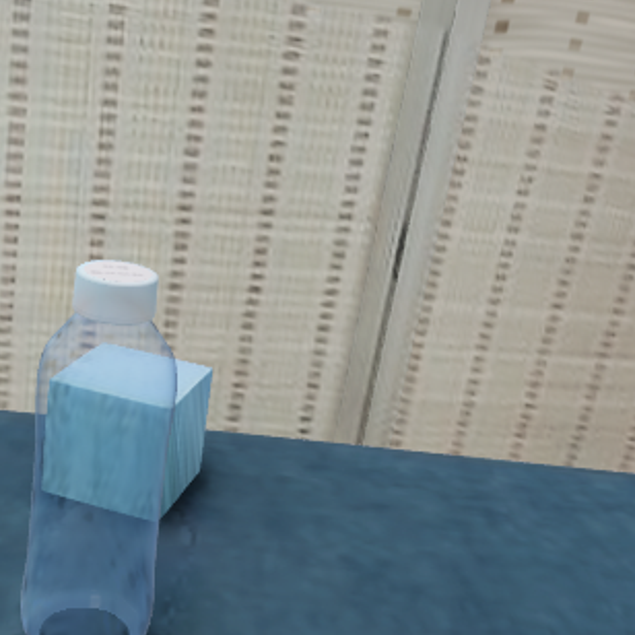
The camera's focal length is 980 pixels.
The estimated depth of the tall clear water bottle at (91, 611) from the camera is thirty-eight centimetres.
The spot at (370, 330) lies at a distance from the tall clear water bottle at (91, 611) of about fifty-one centimetres.
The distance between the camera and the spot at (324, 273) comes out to eighty-four centimetres.
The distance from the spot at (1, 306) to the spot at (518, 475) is forty-three centimetres.
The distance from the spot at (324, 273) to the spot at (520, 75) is twenty-two centimetres.
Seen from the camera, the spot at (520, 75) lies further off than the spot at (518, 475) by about seventeen centimetres.
